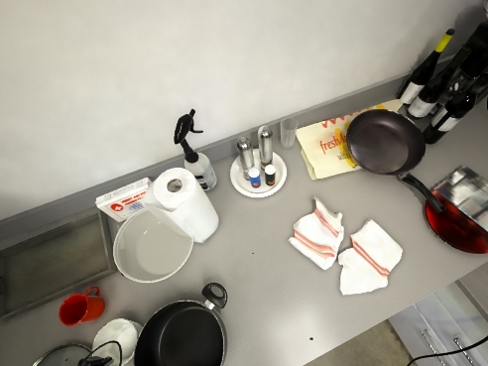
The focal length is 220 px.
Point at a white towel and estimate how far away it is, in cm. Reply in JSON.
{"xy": [368, 257], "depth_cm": 74.6}
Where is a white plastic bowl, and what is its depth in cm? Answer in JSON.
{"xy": [137, 253], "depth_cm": 79.7}
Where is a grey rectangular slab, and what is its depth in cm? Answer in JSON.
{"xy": [65, 249], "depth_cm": 80.7}
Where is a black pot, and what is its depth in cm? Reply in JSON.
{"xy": [168, 338], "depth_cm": 68.9}
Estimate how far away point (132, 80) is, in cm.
57.0
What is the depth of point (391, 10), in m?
0.697
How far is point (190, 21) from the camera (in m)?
0.513
